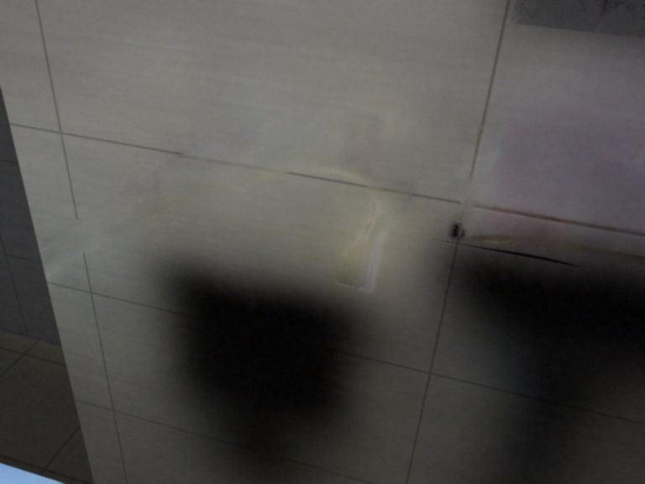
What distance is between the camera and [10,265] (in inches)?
64.77

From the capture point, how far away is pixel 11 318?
1764 mm

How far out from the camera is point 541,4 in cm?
60.8

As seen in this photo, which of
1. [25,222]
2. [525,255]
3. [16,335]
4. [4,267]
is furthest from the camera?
[16,335]

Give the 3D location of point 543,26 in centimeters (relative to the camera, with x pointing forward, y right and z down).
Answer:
(61.7, 23.7, -23.0)

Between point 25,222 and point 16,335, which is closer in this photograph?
point 25,222

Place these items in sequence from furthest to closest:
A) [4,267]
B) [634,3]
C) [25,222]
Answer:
[4,267] → [25,222] → [634,3]

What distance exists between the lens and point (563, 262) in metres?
0.74

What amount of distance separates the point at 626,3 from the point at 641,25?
0.03 metres

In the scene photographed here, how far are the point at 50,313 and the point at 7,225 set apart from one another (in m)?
0.29

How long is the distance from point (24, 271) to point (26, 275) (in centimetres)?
1.1

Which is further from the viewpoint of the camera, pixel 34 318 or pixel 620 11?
pixel 34 318

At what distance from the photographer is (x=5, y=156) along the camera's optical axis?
1.45 m

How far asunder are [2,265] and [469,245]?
1.42m

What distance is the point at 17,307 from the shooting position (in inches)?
68.12

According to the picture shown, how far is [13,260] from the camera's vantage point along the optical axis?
162.9cm

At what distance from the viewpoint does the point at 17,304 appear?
172.2cm

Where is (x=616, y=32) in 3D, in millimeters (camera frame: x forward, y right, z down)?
(602, 307, -218)

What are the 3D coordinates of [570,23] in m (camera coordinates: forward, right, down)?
(0.609, 0.262, -0.230)

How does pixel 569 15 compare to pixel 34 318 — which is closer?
pixel 569 15

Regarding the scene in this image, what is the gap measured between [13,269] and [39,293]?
0.322 feet

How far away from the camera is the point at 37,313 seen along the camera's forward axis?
171.6cm
